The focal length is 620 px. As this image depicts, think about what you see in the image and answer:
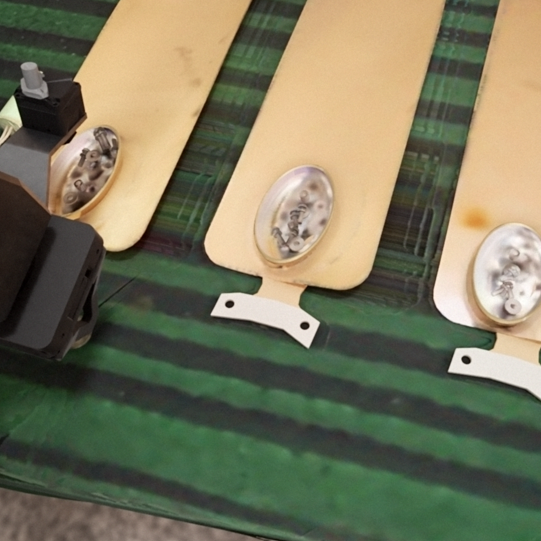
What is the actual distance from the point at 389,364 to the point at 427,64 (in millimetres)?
264

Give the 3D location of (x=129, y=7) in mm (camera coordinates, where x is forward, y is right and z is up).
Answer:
(583, -129, 242)

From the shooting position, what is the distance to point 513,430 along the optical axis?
394 millimetres

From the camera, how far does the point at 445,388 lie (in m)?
0.408

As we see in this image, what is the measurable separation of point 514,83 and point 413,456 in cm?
33.1

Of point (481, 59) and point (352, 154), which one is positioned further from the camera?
point (481, 59)

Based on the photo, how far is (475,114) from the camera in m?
0.512

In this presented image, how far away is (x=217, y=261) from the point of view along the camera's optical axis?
45.4 centimetres

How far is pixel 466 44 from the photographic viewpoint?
0.555 m

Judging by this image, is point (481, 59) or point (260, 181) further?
point (481, 59)

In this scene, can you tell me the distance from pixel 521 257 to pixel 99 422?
1.031 feet

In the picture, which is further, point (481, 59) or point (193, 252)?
point (481, 59)

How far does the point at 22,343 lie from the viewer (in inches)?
11.50

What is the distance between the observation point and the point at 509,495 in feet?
1.230

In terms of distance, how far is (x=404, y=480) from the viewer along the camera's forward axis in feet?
1.251

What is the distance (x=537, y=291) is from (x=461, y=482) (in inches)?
5.69

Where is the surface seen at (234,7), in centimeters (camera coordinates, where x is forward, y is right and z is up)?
(56.2, -3.2, 23.4)

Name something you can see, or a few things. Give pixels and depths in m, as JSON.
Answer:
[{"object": "screws", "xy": [302, 214], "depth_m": 0.459}]
